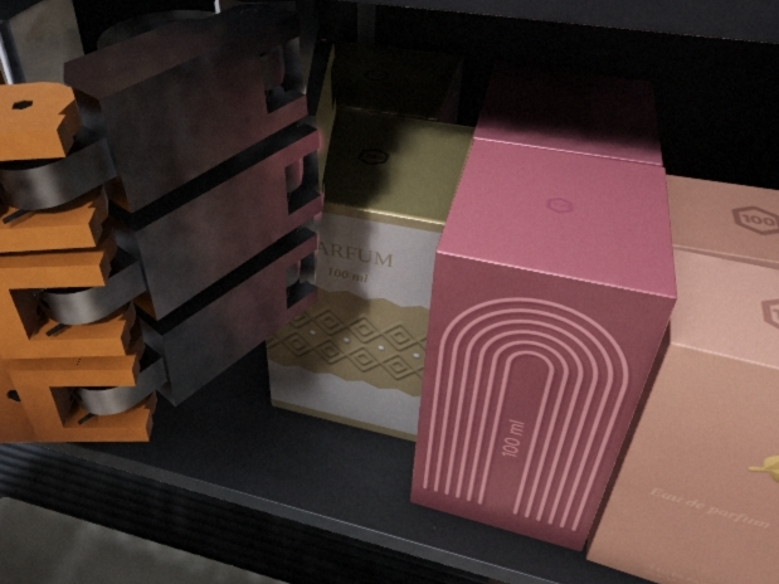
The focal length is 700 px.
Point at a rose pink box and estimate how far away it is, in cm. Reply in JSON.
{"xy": [541, 349], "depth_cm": 27.1}
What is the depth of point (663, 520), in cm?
29.8
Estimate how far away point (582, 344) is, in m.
0.26
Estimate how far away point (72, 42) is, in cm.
39.7
